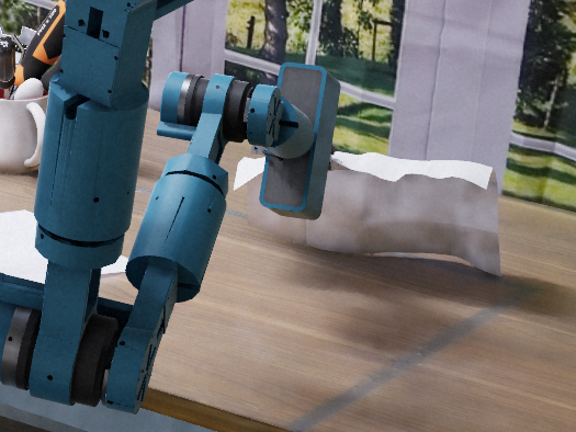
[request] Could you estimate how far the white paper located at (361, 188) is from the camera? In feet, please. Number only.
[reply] 9.7
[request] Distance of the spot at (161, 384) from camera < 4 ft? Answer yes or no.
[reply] no
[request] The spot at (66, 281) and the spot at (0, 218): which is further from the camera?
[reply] spot at (0, 218)
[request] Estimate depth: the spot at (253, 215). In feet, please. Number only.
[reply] 9.9
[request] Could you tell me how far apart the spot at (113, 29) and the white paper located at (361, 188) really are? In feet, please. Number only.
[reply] 2.5
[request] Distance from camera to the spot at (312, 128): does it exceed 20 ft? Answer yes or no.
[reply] no
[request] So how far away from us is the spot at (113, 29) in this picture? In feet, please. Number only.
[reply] 7.3
